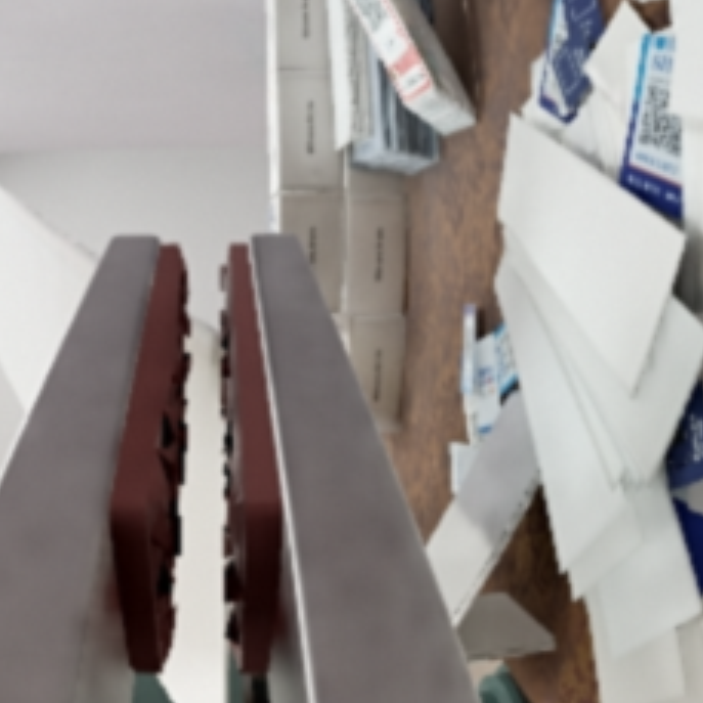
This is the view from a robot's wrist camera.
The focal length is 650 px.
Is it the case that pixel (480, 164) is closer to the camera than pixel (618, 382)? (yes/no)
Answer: no
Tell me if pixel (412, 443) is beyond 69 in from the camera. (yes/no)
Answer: no
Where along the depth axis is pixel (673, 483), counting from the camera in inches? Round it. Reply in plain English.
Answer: Its depth is about 12 in.
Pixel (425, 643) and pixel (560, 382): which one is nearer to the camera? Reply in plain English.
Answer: Should be pixel (425, 643).
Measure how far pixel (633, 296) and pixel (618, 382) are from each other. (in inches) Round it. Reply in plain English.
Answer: I get 2 in.
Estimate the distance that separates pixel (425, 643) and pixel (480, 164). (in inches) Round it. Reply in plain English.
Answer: Best guess: 25 in.
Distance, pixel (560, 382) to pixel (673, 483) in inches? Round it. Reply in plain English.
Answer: 5 in or so.
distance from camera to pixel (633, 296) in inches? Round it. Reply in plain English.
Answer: Roughly 12 in from the viewpoint.
